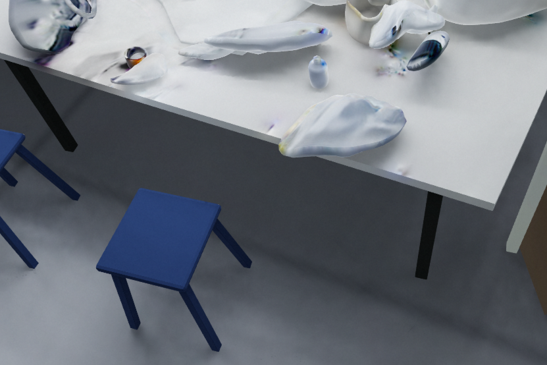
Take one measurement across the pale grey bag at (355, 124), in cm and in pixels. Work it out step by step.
True size ≈ 34.3 cm
Edge pixels: (285, 132), (405, 119)
Size in pixels = sqrt((405 - 285)^2 + (132 - 119)^2) = 121 px
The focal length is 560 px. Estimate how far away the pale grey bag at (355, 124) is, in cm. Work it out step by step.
Depth = focal length * true size / size in pixels = 560 * 34.3 / 121 = 158.7 cm
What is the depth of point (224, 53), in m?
1.832
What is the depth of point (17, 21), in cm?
191.4
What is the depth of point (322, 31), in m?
1.737
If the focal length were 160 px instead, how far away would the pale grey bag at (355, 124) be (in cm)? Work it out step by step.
Depth = focal length * true size / size in pixels = 160 * 34.3 / 121 = 45.4 cm
